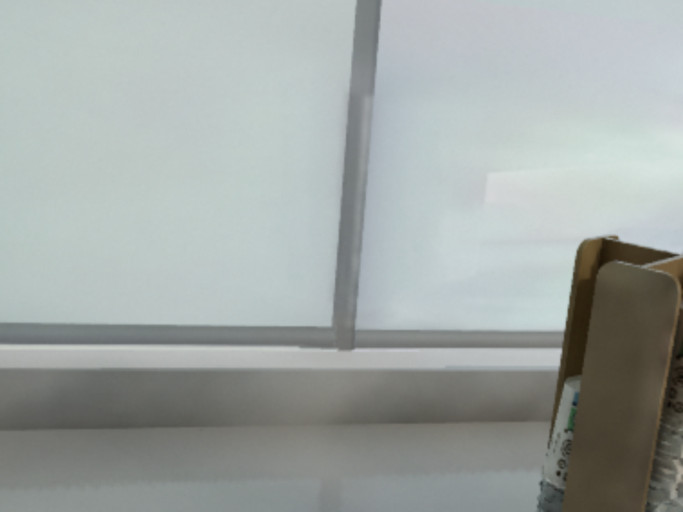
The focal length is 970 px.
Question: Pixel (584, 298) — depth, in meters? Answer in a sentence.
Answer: Pixel (584, 298) sits 1.08 m from the camera.

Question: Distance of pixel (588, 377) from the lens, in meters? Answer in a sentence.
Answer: The camera sees pixel (588, 377) at a depth of 0.99 m.

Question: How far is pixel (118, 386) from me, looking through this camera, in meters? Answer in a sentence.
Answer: The camera is separated from pixel (118, 386) by 1.59 m.

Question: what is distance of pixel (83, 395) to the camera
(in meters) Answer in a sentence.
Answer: By my estimate, pixel (83, 395) is 1.58 m from the camera.

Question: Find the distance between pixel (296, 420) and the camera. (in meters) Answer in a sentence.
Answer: Pixel (296, 420) has a depth from the camera of 1.66 m.

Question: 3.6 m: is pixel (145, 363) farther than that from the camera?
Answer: nope

